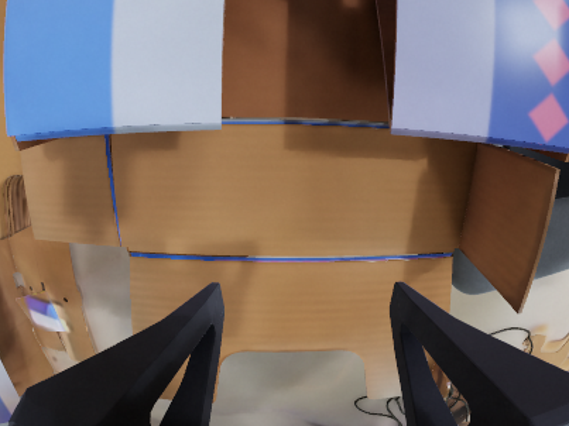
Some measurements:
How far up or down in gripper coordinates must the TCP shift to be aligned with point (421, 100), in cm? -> Move the gripper 6.2 cm up.
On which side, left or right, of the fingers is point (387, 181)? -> Looks like right.
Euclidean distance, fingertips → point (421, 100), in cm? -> 8.3 cm.
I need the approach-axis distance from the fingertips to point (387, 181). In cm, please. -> Point (387, 181) is 10.3 cm ahead.
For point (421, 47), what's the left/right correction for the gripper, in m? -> Around 0.043 m right.
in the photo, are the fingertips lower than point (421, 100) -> Yep.
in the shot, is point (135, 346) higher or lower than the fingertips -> In the shot, point (135, 346) appears lower than the fingertips.
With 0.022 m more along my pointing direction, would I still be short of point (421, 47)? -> Yep.
